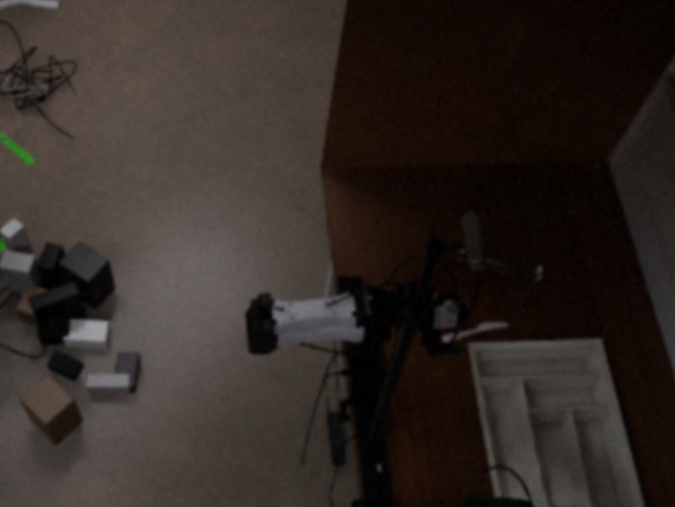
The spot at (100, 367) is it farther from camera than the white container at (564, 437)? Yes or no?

yes

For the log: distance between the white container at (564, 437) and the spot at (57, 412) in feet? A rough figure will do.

5

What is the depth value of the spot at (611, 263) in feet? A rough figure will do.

8

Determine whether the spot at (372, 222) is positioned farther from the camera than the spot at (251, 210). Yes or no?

no

